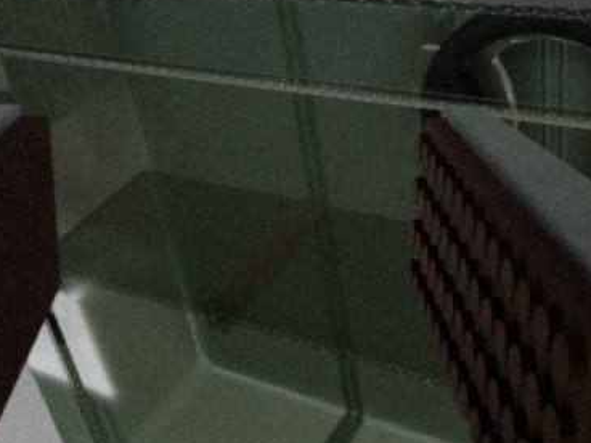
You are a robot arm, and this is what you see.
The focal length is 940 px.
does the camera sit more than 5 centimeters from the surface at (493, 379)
yes
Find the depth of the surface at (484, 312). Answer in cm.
7.3 centimeters
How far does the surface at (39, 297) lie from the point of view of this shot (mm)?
94 millimeters
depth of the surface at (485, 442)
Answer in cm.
7.2 centimeters
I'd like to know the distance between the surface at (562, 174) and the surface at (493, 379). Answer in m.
0.019 meters
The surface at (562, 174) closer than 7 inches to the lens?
yes
